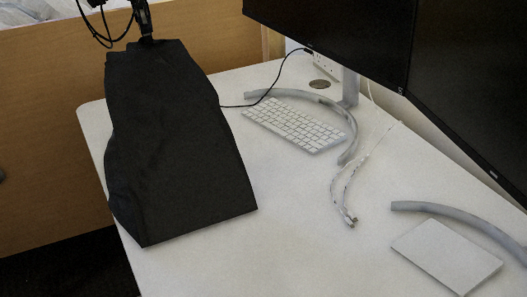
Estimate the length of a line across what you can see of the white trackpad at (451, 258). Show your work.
True size ≈ 15.9 cm
Endpoints: (412, 230), (483, 281)
Size in the image = √((483 - 412)² + (281 - 230)²) = 87 px
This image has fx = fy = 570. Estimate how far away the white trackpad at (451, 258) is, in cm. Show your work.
Depth = focal length × true size / size in the image = 570 × 15.9 / 87 = 104.2 cm
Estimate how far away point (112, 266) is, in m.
2.120
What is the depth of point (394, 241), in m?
1.053
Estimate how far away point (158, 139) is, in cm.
112.2
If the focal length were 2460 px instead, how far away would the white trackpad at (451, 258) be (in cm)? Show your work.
Depth = focal length × true size / size in the image = 2460 × 15.9 / 87 = 449.6 cm
